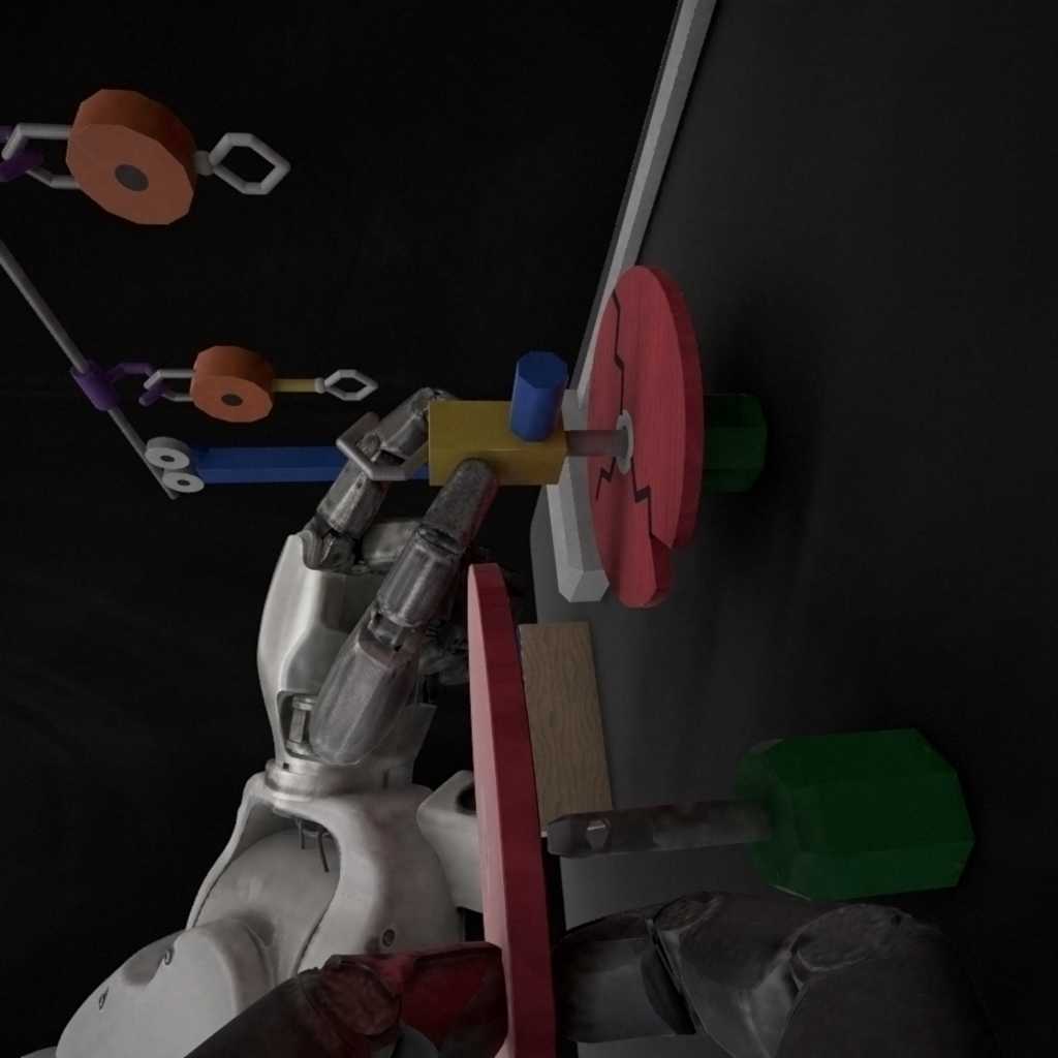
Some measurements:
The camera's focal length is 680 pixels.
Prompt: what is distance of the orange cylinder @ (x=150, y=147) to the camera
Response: 26.4cm

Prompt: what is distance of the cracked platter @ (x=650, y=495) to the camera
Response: 22.5cm

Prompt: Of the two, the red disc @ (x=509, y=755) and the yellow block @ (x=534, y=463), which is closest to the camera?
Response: the red disc

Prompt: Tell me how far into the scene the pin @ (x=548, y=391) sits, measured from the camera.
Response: 21.4cm

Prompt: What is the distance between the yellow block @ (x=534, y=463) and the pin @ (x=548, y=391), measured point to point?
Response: 3.5cm

